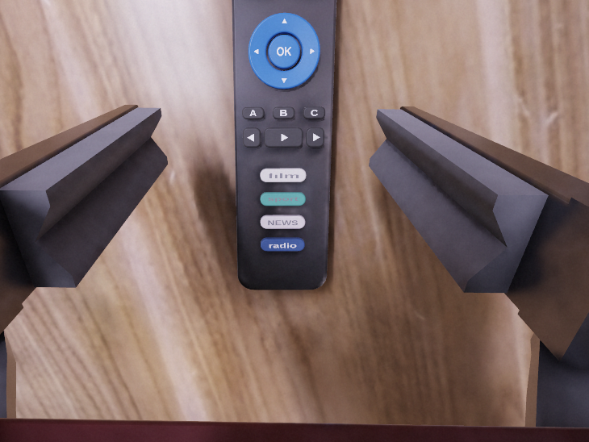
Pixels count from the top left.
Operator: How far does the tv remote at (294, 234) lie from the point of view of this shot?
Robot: 138 millimeters.
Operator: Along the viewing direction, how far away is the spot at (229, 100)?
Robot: 138 millimeters.
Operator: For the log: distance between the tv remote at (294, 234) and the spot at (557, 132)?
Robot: 126 millimeters.
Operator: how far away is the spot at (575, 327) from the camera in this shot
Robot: 51 millimeters.
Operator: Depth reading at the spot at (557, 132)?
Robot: 156 millimeters.
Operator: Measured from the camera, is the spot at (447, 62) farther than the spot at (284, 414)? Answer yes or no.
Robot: No.
